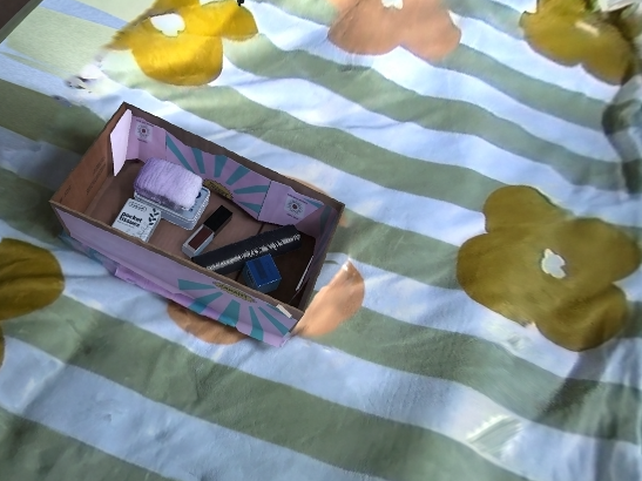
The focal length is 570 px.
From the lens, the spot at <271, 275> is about 29.4 inches away.
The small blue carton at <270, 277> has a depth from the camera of 29.3 inches.
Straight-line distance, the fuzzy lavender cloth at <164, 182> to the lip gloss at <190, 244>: 3.4 inches.
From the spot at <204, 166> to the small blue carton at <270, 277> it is 7.3 inches.
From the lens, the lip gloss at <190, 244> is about 29.7 inches away.
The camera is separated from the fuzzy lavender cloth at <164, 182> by 29.3 inches.
